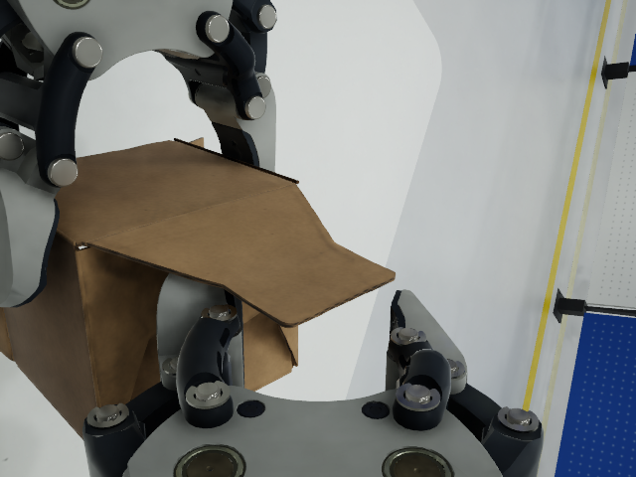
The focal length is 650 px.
### What depth does the camera see the spot at (172, 142) at? Round it.
Looking through the camera, the spot at (172, 142) is about 11 inches away.

### What's the depth of the spot at (24, 195) in this frame? Round it.
The distance from the camera to the spot at (24, 195) is 7 inches.

### Please tell me the depth of the spot at (213, 112) as seen from the camera. Round it.
From where the picture was taken, the spot at (213, 112) is about 9 inches away.

